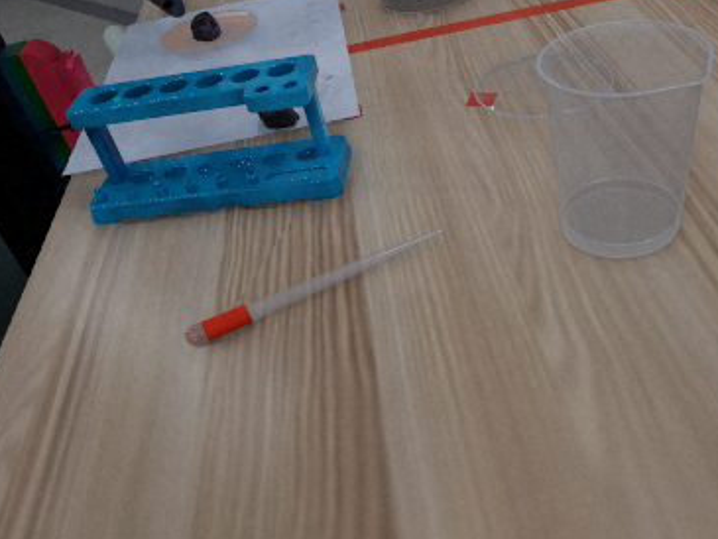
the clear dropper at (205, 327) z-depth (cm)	38
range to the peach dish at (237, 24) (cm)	73
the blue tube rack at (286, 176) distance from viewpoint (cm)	47
